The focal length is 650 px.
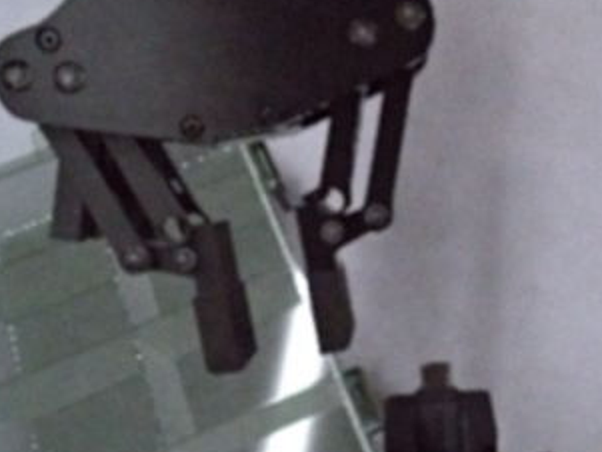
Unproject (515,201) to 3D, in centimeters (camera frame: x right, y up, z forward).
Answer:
(10.1, 1.2, 29.8)

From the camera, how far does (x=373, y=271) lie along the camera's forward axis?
29.7 centimetres

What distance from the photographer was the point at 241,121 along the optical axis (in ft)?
0.463

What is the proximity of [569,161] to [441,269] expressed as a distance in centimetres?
8.5

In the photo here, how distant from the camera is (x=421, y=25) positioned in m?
0.137

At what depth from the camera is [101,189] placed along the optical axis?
0.149 metres

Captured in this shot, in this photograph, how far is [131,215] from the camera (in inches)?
6.00

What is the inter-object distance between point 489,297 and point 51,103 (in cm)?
19.6

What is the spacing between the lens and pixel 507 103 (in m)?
0.324

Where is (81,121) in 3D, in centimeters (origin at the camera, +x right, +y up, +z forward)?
(-4.3, 2.1, 14.5)

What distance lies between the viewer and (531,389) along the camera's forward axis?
10.14 inches

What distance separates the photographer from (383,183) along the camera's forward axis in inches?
5.58

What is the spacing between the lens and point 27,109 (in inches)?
5.77

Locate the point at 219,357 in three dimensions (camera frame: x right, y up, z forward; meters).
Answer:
(-0.017, -0.029, 0.149)

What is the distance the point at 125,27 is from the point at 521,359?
20.0 centimetres
